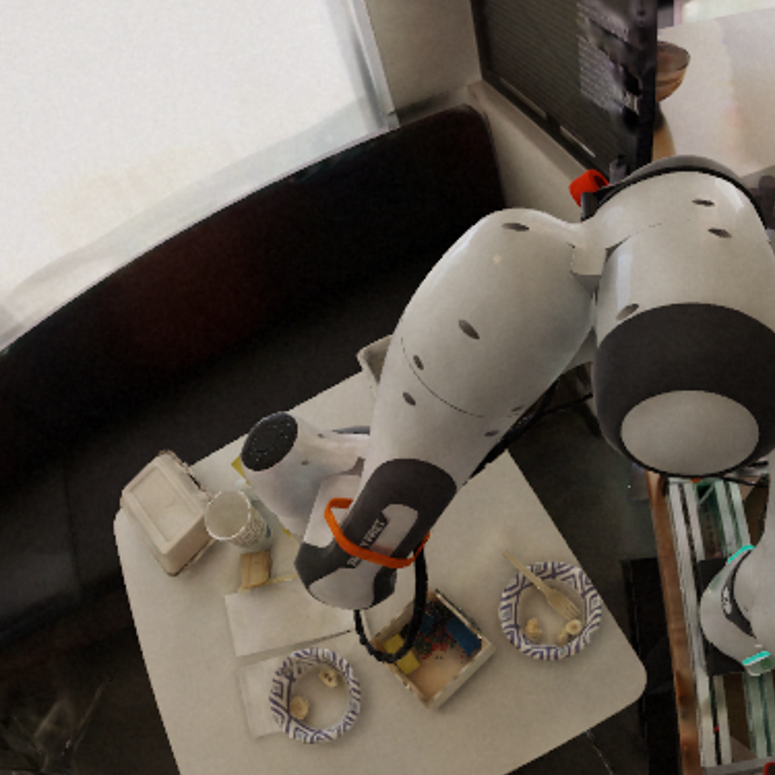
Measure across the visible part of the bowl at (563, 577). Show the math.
True size ≈ 15.0 cm
Opposite edges: (504, 633), (594, 588)
Apparent size = √((594 − 504)² + (633 − 588)²) = 101 px
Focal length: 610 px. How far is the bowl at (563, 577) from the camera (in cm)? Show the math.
Depth = focal length × true size ÷ apparent size = 610 × 15.0 ÷ 101 = 90.6 cm
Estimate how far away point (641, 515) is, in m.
1.695
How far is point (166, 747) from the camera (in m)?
1.566
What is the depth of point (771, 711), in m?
0.731
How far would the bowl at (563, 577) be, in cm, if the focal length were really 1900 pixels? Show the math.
Depth = focal length × true size ÷ apparent size = 1900 × 15.0 ÷ 101 = 282.2 cm
